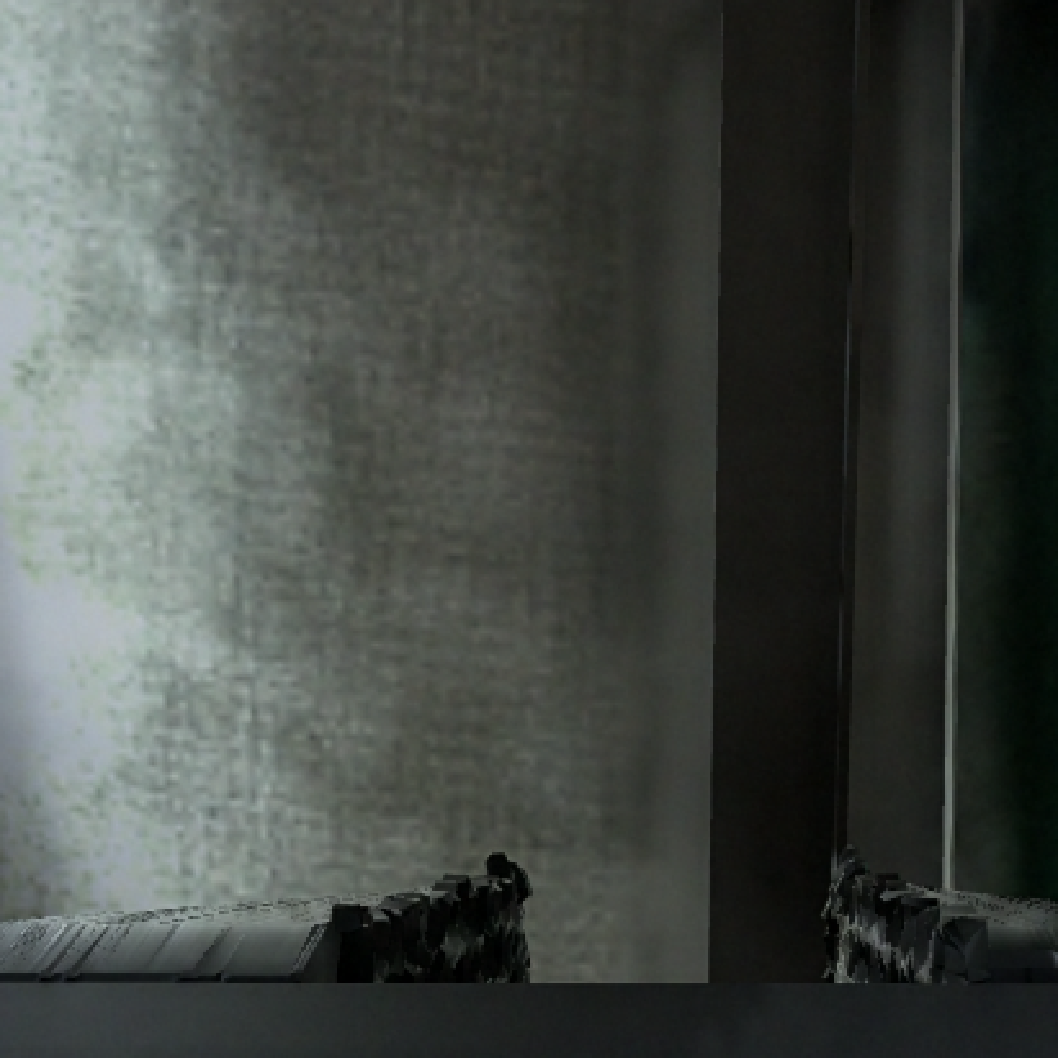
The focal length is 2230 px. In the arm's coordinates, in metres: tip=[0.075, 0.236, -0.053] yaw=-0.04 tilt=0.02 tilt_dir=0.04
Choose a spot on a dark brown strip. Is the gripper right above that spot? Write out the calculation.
Dark brown strip: at (773, 364)
Spot straight below the gripper: (684, 825)
Error right in the image ≈ 0.008 m
Error up in the image ≈ 0.046 m
Image right, in the arm's axes = (cos(yaw), sin(yaw)) = (cos(-0.04), sin(-0.04)) = (0.999, -0.040)
Image up, in the arm's axes = (-sin(yaw), cos(yaw)) = (0.040, 0.999)
Move = error right * image right + error up * image up = 0.008 * (0.999, -0.040) + 0.046 * (0.040, 0.999) = (0.010, 0.046) m
Target = tip + move = (0.075, 0.236) + (0.010, 0.046) = (0.085, 0.282) m
Length of the move = sqrt(0.010^2 + 0.046^2) = 0.047 m
Lined up (within 0.02 m)? 0.047 >= 0.02, so no
